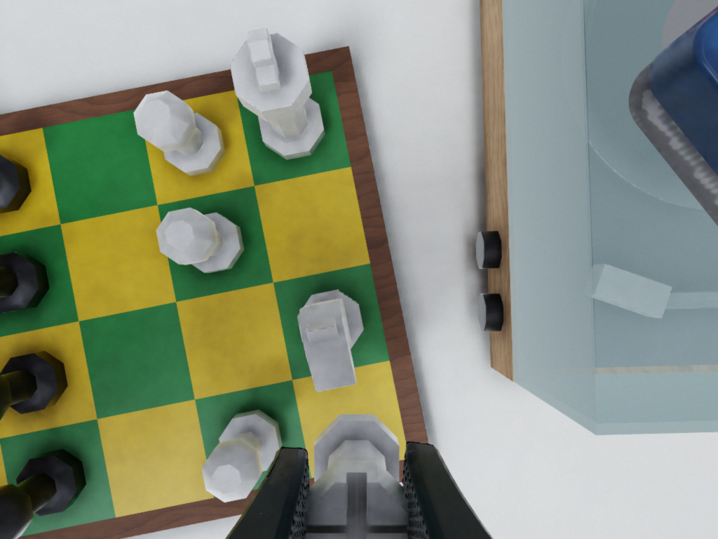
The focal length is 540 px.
What is the depth gap between the gripper fingertips and the white king at pixel <298, 130>, along the approach direction only? (Unit: millimeters) Leave out the unit.
Answer: 94
whats the distance gripper tips -> the white pawn at pixel <228, 475>
(Unit: millimeters) Leave out the unit.
Answer: 56
Does the white king at pixel <298, 130> lie on the left-hand or right-hand side of the gripper?
Answer: left
If the end effector travels 110 mm straight along where it's pointed, does it stop short of the black pawn at pixel <52, 486>?
Answer: Nope.
gripper to the black pawn at pixel <52, 486>: go left or go right?
Answer: left
How far past the fingertips, in the pointing direction, is the white knight at pixel <327, 315>? (Unit: millimeters) Leave out the unit.
Answer: 46
